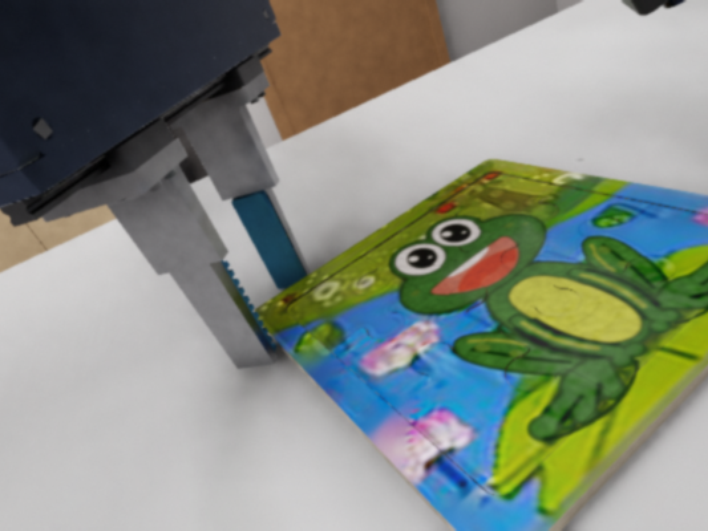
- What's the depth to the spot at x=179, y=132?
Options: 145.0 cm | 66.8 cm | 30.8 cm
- 66.8 cm
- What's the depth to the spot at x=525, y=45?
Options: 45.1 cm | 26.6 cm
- 45.1 cm
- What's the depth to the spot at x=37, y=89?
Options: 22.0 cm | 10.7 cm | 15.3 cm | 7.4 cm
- 10.7 cm
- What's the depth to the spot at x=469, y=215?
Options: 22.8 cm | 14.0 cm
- 22.8 cm
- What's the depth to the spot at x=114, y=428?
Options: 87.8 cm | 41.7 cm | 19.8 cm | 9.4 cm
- 19.8 cm
